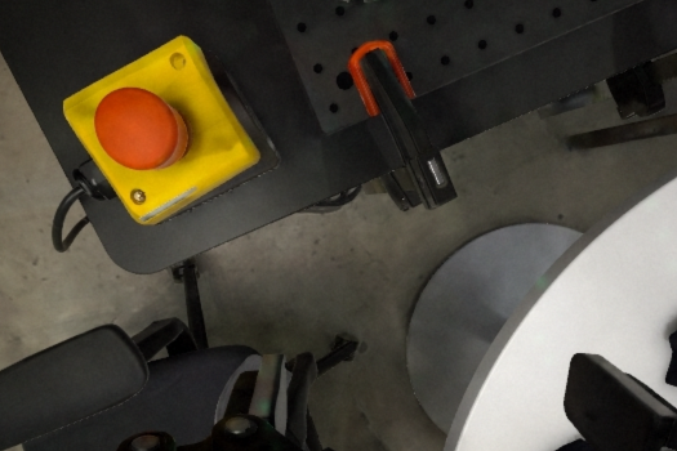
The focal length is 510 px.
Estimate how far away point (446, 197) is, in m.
0.305
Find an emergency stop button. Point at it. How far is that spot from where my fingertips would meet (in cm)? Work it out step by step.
Where the fingertips would meet: pixel (418, 364), depth ≈ 16.7 cm
Emergency stop button: pixel (151, 130), depth ≈ 23.0 cm
Ahead = object depth - fingertip depth = 23.0 - 16.7 = 6.3 cm
Right of the fingertips ≈ -10.7 cm
Down from the fingertips ≈ -9.6 cm
Straight-line distance = sqrt(ahead^2 + right^2 + down^2) = sqrt(6.3^2 + (-10.7)^2 + (-9.6)^2) = 15.7 cm
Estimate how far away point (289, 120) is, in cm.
33.1
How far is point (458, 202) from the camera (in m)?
1.183
